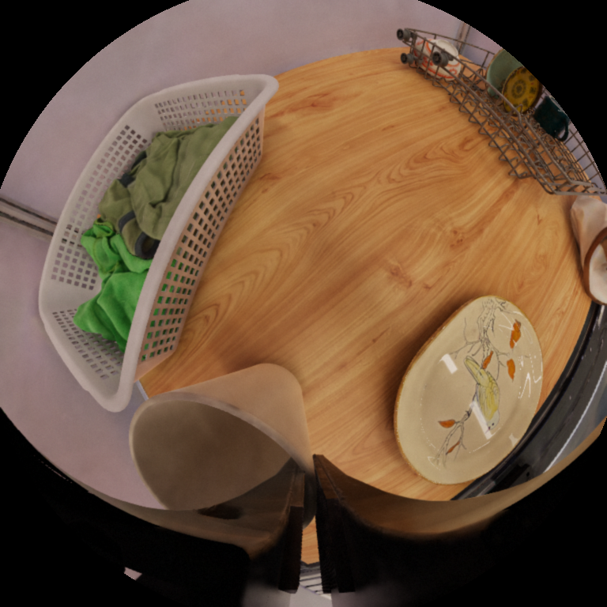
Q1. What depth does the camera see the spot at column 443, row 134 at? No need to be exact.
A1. 22 cm.

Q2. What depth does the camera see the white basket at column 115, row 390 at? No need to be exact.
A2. 13 cm.

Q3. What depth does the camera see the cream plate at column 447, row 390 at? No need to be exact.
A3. 18 cm.

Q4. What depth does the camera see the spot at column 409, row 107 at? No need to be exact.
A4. 23 cm.

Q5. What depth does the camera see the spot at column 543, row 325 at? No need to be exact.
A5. 17 cm.

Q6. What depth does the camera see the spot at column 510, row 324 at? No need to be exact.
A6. 17 cm.

